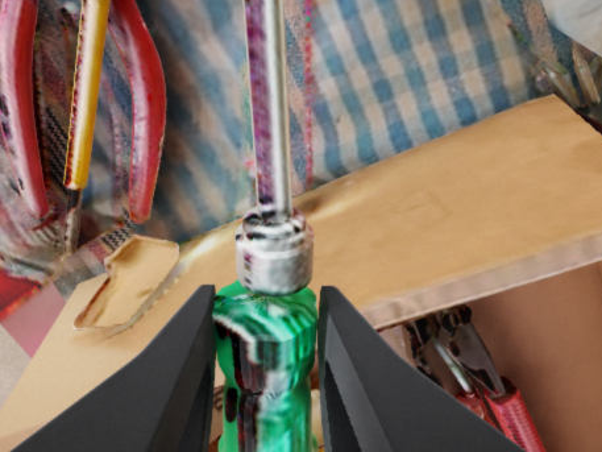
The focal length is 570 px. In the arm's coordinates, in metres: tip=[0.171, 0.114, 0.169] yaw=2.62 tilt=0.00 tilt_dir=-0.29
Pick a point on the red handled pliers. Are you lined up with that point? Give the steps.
Red handled pliers: pixel (27, 150)
Where the gripper would land: (267, 102)
Error right in the image ~ -0.091 m
Error up in the image ~ -0.015 m
Image right, in the arm's axes = (cos(yaw), sin(yaw)) = (cos(2.62), sin(2.62)) = (-0.867, 0.498)
Image up, in the arm's axes = (-sin(yaw), cos(yaw)) = (-0.498, -0.867)
Move = error right * image right + error up * image up = -0.091 * (-0.867, 0.498) + (-0.015) * (-0.498, -0.867) = (0.086, -0.032) m
Target = tip + move = (0.171, 0.114) + (0.086, -0.032) = (0.257, 0.082) m
Distance to move = sqrt(0.086**2 + (-0.032)**2) = 0.092 m
Lined up (within 0.02 m)? 0.092 >= 0.02, so no
